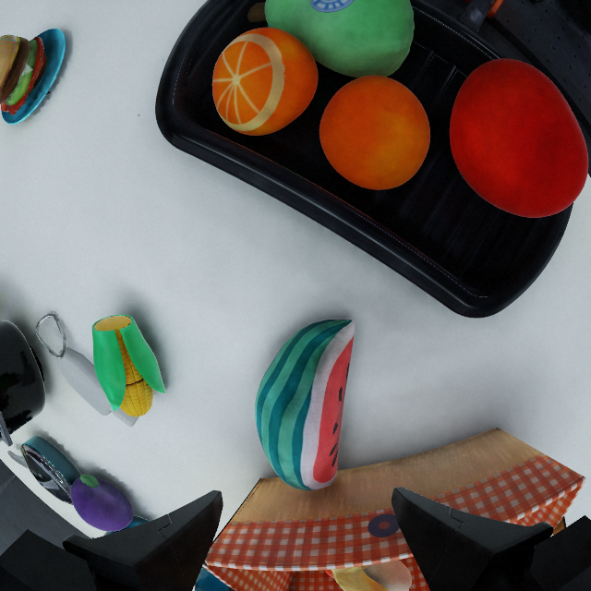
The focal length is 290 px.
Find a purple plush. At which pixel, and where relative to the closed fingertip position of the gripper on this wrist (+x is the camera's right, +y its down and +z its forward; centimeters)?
(114, 514), offset (-21.1, 15.2, 10.4)

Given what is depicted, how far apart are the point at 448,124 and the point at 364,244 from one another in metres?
0.10

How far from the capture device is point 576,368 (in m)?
0.17

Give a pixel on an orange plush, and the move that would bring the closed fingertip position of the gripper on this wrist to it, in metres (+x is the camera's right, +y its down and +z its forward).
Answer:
[376, 156], offset (0.029, -0.157, -0.001)

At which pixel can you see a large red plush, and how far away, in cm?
[511,155], 8.2 cm

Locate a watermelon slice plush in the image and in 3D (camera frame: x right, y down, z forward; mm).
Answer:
(307,369), at (6, 38, 146)

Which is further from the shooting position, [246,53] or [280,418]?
[280,418]

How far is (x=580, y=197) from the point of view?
13.8cm

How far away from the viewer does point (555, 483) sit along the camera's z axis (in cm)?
10.3

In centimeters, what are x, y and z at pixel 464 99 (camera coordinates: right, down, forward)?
(7.3, -8.4, 9.1)

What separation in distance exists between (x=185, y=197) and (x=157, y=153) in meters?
0.04

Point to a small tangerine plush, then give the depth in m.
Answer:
[269, 89], 0.104 m

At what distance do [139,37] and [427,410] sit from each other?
355 millimetres

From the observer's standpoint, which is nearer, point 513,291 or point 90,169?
point 513,291

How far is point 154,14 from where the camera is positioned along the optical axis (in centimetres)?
12.7

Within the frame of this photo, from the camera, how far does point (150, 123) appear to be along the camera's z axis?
153mm

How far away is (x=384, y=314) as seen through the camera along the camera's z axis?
17.5 cm

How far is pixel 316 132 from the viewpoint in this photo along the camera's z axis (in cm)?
14.8

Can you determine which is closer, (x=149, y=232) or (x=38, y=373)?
(x=149, y=232)

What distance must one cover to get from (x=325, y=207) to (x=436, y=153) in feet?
0.26

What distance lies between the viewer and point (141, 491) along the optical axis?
254 mm

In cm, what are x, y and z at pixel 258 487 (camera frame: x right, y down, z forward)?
(-3.2, 16.3, 21.0)
